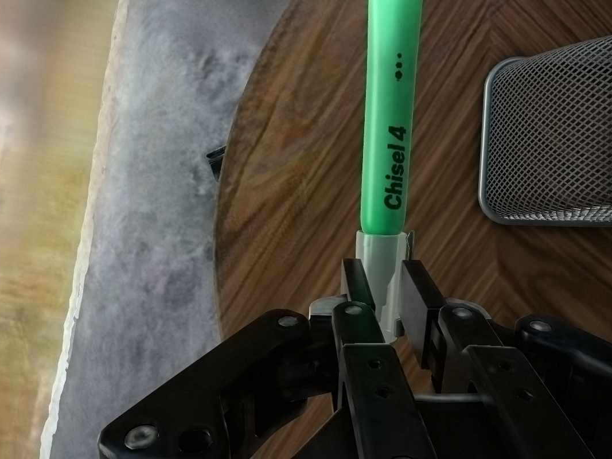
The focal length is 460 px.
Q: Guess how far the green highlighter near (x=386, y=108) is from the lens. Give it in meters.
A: 0.158 meters
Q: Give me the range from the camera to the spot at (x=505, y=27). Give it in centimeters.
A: 27.7 centimeters
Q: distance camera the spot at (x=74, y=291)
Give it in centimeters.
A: 84.3 centimeters
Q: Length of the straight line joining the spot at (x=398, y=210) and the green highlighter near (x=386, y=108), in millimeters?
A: 36 millimeters
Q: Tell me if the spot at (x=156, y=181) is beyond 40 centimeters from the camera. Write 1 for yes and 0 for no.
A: 1
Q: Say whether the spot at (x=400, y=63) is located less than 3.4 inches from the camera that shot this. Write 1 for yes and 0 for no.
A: 0
